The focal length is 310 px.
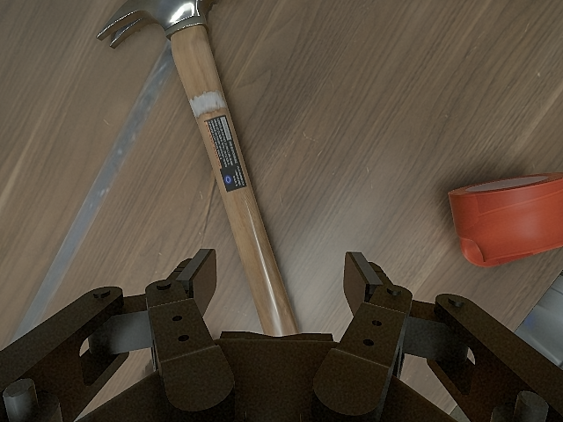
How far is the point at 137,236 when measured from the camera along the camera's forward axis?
0.351 metres

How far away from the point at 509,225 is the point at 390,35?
21.2cm

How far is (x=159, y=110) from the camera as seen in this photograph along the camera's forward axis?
1.103 feet

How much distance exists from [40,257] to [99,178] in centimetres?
12.2

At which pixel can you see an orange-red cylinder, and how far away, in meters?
(537, 220), 0.231 meters

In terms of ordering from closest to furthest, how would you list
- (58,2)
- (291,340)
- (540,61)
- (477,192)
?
1. (291,340)
2. (477,192)
3. (540,61)
4. (58,2)

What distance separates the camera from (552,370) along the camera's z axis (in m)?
0.071

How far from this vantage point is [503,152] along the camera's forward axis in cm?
31.1

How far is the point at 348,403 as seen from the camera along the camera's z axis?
52mm

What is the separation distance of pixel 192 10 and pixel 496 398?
0.355 metres

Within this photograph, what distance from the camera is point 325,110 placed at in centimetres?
32.2

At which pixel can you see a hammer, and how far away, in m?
(192, 69), 0.301 m

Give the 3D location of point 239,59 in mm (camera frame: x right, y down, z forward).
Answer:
(-44, -160, 324)

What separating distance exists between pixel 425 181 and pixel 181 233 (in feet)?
0.884

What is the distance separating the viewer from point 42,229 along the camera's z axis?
360 millimetres

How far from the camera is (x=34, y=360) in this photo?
0.071 m

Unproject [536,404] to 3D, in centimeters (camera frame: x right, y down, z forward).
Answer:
(5.1, 3.9, 6.2)

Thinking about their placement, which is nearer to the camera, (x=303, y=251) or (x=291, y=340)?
(x=291, y=340)

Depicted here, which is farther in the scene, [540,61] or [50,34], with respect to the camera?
[50,34]
